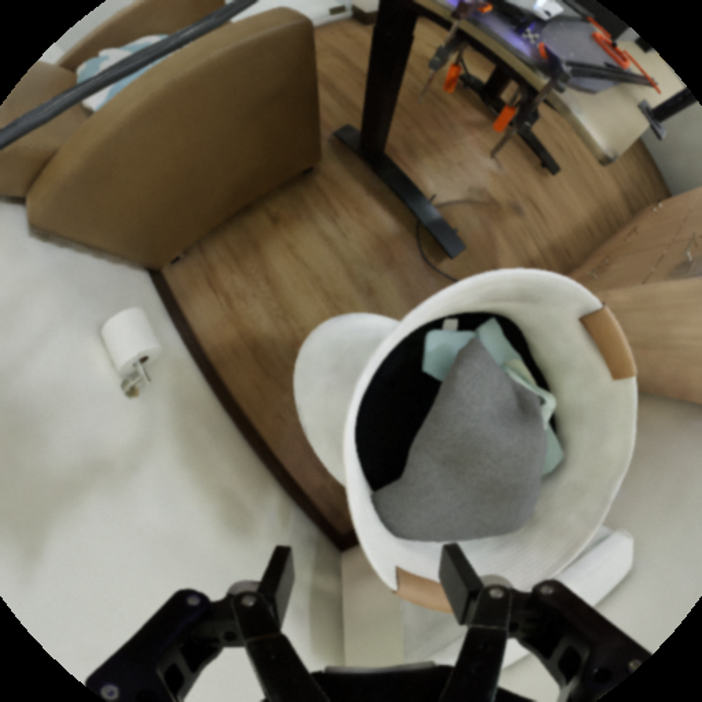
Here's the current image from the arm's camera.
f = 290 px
How far am I from the spot at pixel [107, 579], measured at the fingertips (millimeters)?
approximately 423 mm
The gray towel near [465, 449]: offset from the fingertips, in the hand frame (millimeters)?
right 119 mm, up 7 mm, forward 179 mm
In the approach direction, what's the distance between the fingertips and the spot at pixel [374, 505] (millimeters)?
approximately 244 mm
